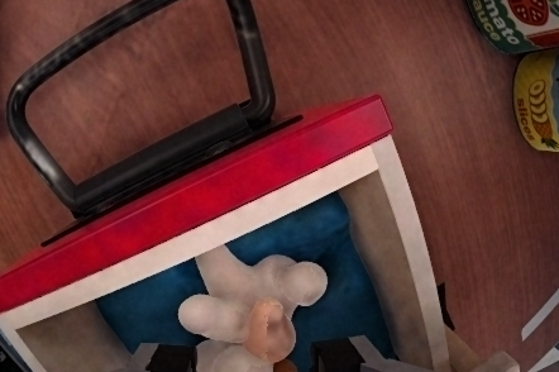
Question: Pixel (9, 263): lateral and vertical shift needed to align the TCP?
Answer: Left 134 millimeters and up 5 millimeters.

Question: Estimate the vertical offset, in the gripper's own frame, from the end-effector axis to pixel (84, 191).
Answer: Up 47 millimeters.

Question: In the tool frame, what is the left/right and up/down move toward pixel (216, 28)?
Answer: Left 14 millimeters and up 120 millimeters.

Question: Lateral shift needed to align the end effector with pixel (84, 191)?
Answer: Left 55 millimeters.

